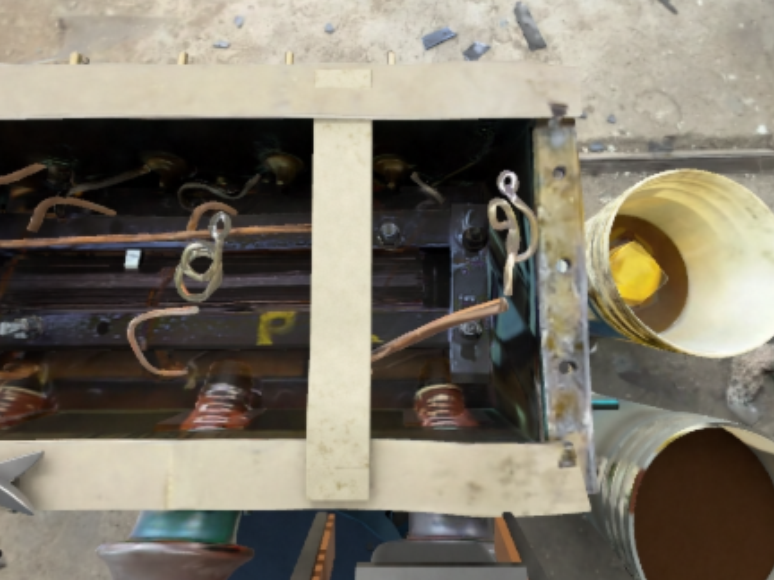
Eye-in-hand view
sideways and up-down fingertip shift to the spot at <522, 194>:
10.2 cm to the right and 15.9 cm up
gripper translation to the spot at <17, 330>:
38.4 cm to the left, 3.2 cm up and 21.9 cm forward
the spot at <447, 366> separation from fingertips:
27.1 cm
